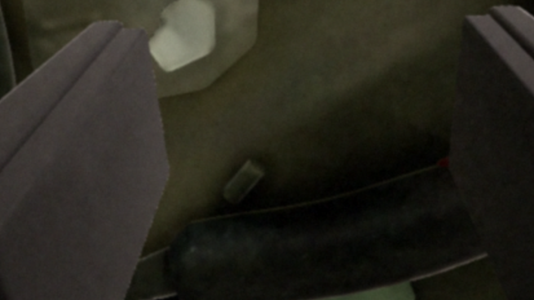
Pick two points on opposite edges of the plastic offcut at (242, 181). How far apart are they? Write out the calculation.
True span ≈ 1.9 cm
Endpoints: (227, 200), (259, 163)
Apparent span = √((259 − 227)² + (200 − 163)²) = 49 px
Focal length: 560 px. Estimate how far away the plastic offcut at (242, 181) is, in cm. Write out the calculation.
Depth = focal length × true span / apparent span = 560 × 1.9 / 49 = 21.7 cm
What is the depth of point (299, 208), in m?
0.208
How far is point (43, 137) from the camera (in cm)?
4.6
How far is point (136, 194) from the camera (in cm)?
6.5
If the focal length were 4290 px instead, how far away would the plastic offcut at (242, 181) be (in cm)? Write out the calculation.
Depth = focal length × true span / apparent span = 4290 × 1.9 / 49 = 166.3 cm
